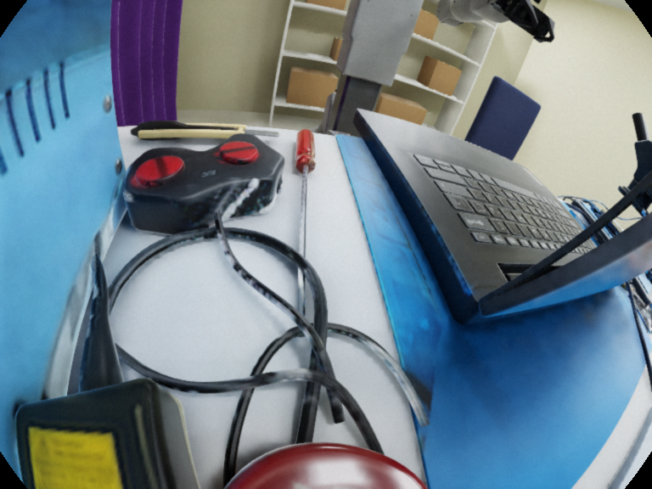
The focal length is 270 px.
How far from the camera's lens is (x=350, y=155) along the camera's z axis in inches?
8.50

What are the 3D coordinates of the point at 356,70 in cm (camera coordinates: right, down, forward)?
(9.0, -52.0, 67.7)

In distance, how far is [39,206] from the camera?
0.049 metres

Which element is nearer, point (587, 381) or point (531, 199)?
point (587, 381)

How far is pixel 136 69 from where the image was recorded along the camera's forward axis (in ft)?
2.457

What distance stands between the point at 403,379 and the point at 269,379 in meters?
0.051

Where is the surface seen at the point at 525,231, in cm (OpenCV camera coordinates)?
(16.3, -1.1, 17.4)

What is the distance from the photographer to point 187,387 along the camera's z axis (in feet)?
0.226

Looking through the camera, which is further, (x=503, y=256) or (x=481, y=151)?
(x=481, y=151)

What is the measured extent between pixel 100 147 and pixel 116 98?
1071 mm

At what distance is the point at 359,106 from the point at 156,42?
1.143 meters

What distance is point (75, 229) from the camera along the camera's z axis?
7.2cm

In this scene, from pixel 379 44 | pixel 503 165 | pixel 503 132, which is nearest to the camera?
pixel 503 165

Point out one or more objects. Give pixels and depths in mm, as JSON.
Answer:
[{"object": "navy blue panel", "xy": [517, 115], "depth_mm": 999}, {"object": "blue mat", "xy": [590, 362], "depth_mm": 113}, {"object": "black laptop screen", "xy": [533, 271], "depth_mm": 78}]

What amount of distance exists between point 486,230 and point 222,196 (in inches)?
6.33

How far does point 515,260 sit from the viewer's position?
0.140 m

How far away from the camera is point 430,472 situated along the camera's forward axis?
6.7cm

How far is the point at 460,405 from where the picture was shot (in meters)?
0.088
